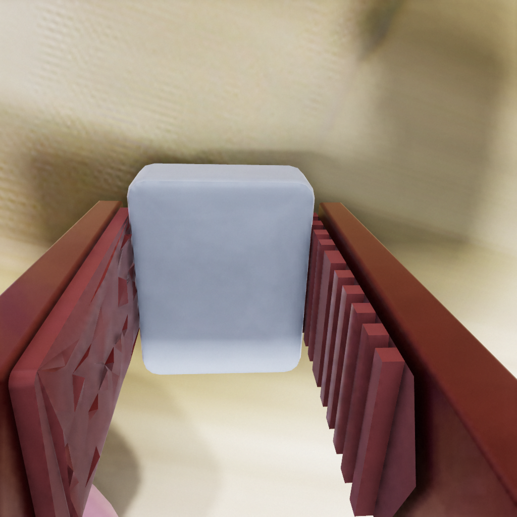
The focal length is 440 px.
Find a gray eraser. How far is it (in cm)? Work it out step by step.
Location: (219, 294)
Edge pixels: (220, 164), (220, 373)
Size in the image = 373 - 164 = 209 px
True size ≈ 3.6 cm
Distance from the camera = focal length × true size / size in the image = 440 × 3.6 / 209 = 7.6 cm
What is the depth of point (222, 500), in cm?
13.7
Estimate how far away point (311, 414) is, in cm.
12.6
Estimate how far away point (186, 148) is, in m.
0.092
